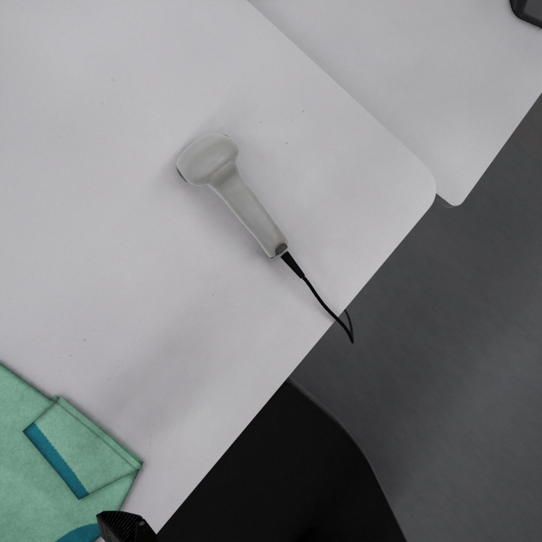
Q1. Is the camera more than 30 cm away from the barcode scanner at <223, 172>? Format: JSON
A1. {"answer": true}

Q2. Is point <252, 195> set back farther from the camera than point <416, 306>? Format: JSON
A2. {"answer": false}

Q3. distance camera point <102, 39>
Use centimetres. Round it. Format: JSON
A3. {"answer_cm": 52}

Q4. Please determine how far apart point <274, 432> and the barcode scanner at <223, 172> are. Use centimetres. Round it. Format: JSON
A4. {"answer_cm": 73}

Q5. the depth at point <89, 113> in centimetres? Round it. Format: JSON
A5. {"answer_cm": 52}

Q6. Estimate the real-world distance between point <416, 306> and point <102, 39>. Use centimetres. Round it. Format: JSON
A6. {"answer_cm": 111}

Q7. Tell me the distance between point <48, 390> and point <252, 195>. Use centimetres. Round it. Format: JSON
A7. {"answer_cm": 32}

Q8. Camera distance of point <274, 432> in centimetres? Round it. Format: JSON
A8. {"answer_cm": 102}

